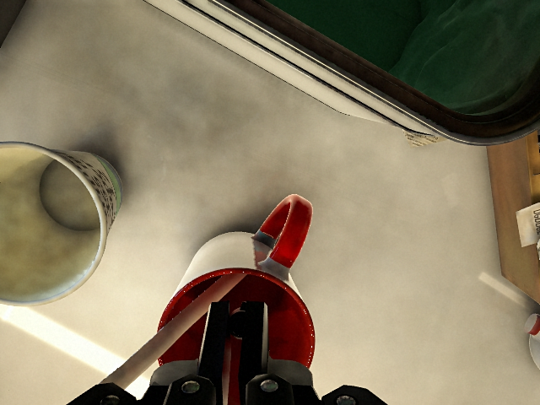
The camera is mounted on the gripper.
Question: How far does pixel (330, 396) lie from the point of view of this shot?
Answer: Approximately 5.0 inches.

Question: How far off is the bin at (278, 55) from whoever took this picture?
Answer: Approximately 8.5 inches.

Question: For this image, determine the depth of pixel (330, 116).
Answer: Approximately 15.4 inches.

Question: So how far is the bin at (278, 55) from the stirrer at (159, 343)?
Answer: Approximately 6.5 inches.

